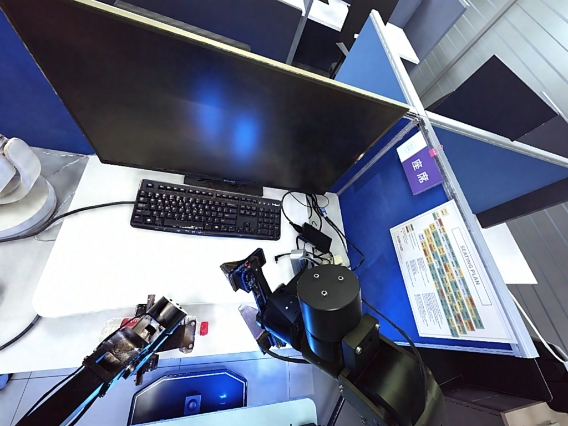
Query: Guess the length of the black keyboard seen at 249,212. Give it in cm. No need to be exact.
Result: 44
Query: Estimate the black keyboard seen at 249,212's real width, not how big it looks in the image. Give it in cm. No need to be exact.
Result: 16
Query: Quick one: depth of the black computer monitor seen at 246,108? Give it in cm. No need to be exact.
Result: 42
